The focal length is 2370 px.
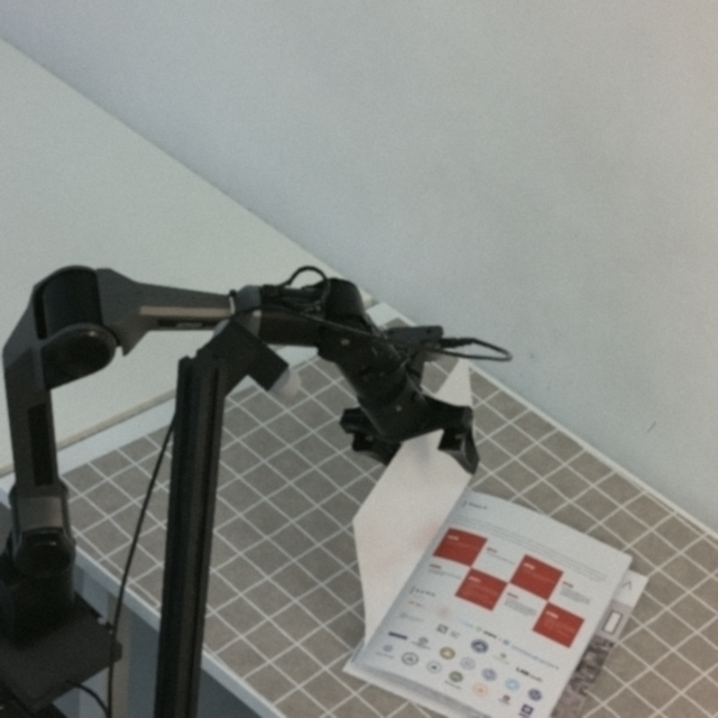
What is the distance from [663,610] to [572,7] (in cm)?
66.9

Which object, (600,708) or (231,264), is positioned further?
(231,264)

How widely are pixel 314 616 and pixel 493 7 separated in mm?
687

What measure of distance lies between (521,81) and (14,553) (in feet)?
2.470

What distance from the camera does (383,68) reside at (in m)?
2.738

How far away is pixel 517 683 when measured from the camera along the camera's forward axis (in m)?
2.500

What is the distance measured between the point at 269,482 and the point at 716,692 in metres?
0.553

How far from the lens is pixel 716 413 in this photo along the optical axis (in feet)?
8.596

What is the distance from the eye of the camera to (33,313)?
87.85 inches

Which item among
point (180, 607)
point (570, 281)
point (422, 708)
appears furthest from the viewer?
point (570, 281)

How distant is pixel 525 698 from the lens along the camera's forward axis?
2.488 m

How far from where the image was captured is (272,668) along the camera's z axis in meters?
2.499

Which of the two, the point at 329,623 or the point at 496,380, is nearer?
the point at 329,623

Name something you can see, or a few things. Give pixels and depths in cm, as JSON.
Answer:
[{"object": "brochure", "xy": [606, 642], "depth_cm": 257.0}, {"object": "white booklet", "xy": [458, 600], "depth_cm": 257.0}]

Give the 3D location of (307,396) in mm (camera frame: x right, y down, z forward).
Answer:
(-60, 44, 2802)

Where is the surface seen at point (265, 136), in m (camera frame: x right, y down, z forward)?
(-0.117, -0.277, 2.952)

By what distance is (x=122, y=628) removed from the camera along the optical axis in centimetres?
273.5

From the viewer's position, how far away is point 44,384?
222.4 centimetres
